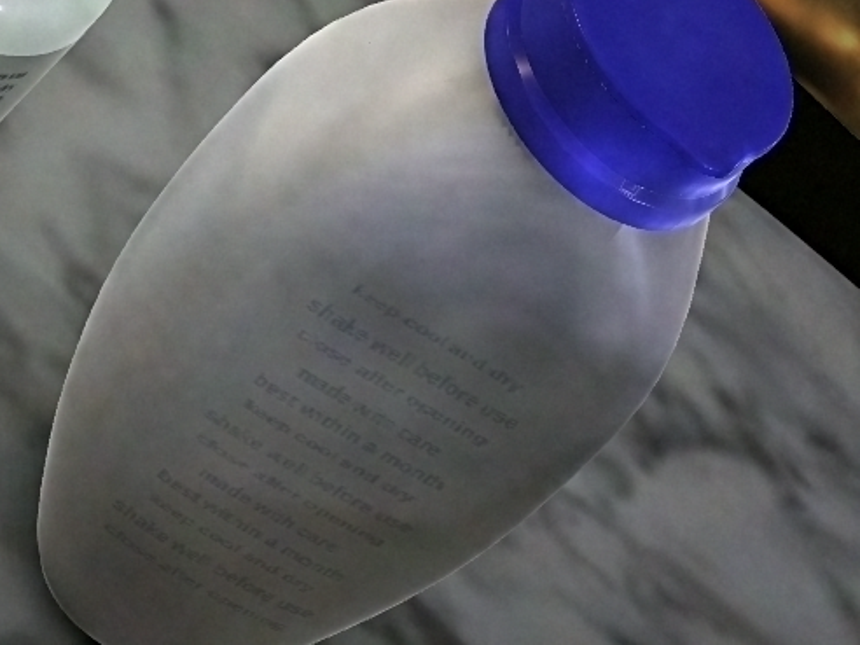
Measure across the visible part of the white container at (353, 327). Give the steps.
Actual size ≈ 6.8 cm
Edges: (174, 176), (500, 539)
Size in pixels = √((500 - 174)² + (539 - 176)²) = 488 px
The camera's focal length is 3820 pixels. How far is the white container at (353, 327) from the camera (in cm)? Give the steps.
Distance = focal length × actual size / size in pixels = 3820 × 6.8 / 488 = 53.2 cm
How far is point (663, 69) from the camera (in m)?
0.483
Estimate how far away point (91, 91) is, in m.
0.632
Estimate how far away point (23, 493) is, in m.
0.568
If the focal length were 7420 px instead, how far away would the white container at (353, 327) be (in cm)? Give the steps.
Distance = focal length × actual size / size in pixels = 7420 × 6.8 / 488 = 103.4 cm
